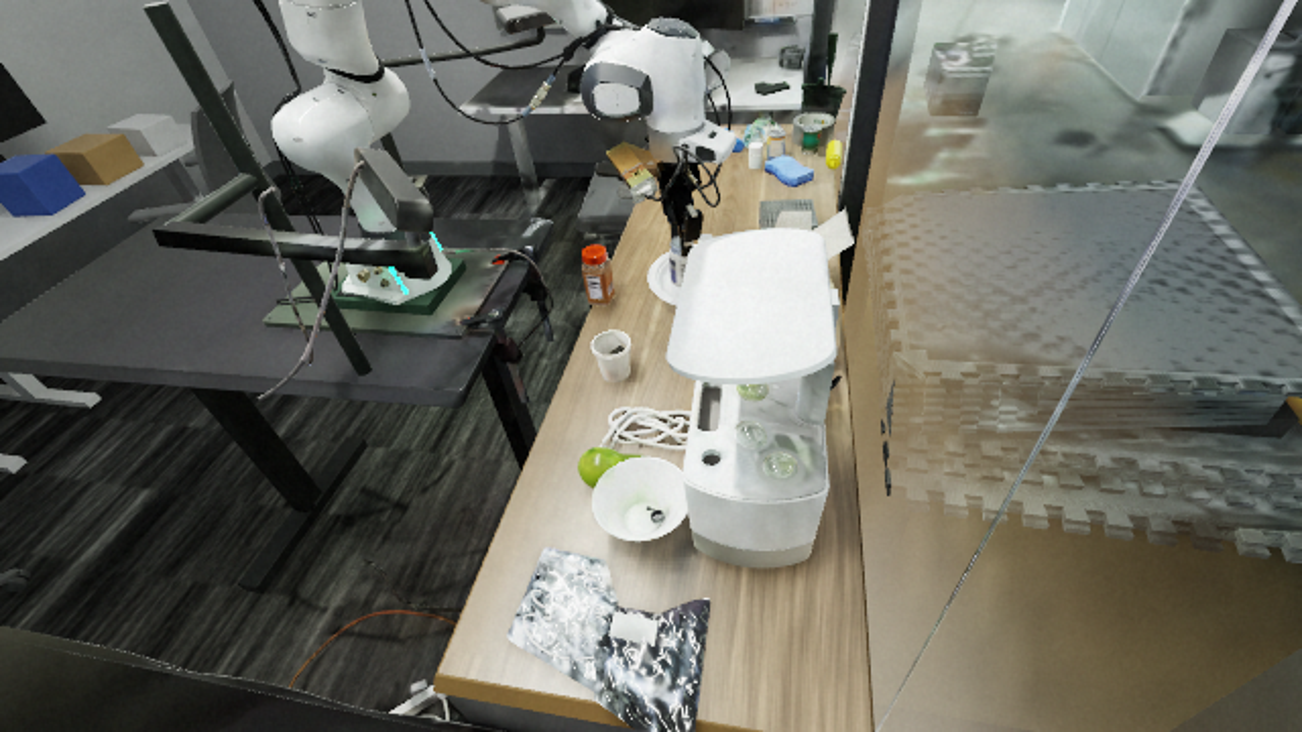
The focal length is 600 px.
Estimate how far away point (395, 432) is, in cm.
239.3
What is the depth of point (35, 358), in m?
1.223
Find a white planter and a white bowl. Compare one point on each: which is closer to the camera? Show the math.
White planter: at (737, 462), depth ~ 64.5 cm
White bowl: at (652, 484), depth ~ 77.8 cm
Comparison: 64.5 < 77.8
Answer: white planter
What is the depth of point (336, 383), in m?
1.095
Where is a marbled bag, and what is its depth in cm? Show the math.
Location: (576, 615)
Edge pixels: (518, 607), (701, 675)
Span in pixels = sqrt((701 - 518)**2 + (675 - 607)**2) = 195 px
Actual span ~ 21.8 cm
Depth = focal length * actual span / span in pixels = 600 * 21.8 / 195 = 67.1 cm
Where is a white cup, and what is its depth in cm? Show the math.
Location: (603, 344)
Edge pixels: (611, 331), (611, 381)
Span in pixels = 381 - 331 = 50 px
Actual span ~ 8.0 cm
Depth = focal length * actual span / span in pixels = 600 * 8.0 / 50 = 96.0 cm
